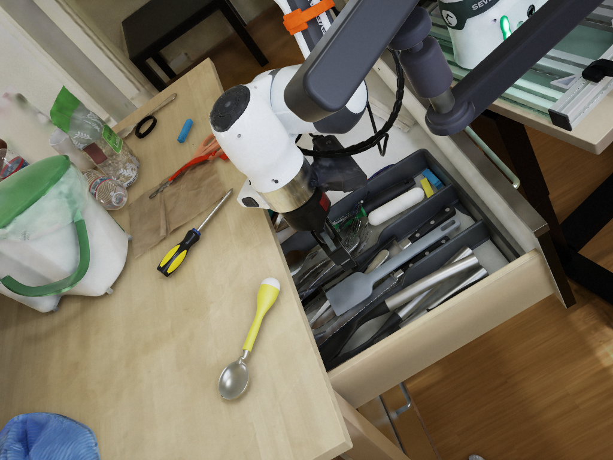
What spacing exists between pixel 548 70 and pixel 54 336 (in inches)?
39.33

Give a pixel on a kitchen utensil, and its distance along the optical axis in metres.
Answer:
(429, 282), 0.953 metres

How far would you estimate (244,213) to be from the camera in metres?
1.049

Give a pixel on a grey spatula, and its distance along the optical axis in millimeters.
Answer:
(349, 288), 1045 millimeters

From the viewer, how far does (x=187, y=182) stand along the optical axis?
119.0 cm

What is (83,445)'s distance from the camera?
35.66 inches

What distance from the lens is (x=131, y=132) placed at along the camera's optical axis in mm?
1458

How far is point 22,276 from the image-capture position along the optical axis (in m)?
1.104

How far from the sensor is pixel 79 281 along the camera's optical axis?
41.89 inches

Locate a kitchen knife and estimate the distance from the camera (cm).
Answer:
[382, 288], 102.1 cm

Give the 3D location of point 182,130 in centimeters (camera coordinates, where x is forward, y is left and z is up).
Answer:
(130.7, 26.3, 21.1)

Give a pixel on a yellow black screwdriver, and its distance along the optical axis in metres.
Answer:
(166,265), 1.033 metres

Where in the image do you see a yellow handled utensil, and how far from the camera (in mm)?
[235, 381], 832 mm

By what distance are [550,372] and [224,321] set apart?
0.992 metres

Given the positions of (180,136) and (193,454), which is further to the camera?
(180,136)

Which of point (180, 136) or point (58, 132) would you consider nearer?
point (180, 136)

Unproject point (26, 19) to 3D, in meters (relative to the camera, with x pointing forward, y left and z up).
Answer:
(2.128, 0.971, 0.728)

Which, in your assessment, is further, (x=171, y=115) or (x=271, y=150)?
(x=171, y=115)

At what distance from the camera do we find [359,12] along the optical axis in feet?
1.167

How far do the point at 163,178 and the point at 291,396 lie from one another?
0.634m

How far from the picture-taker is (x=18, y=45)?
6.842ft

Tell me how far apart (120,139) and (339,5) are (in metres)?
1.649

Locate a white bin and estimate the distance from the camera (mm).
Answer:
(67,254), 1051 mm
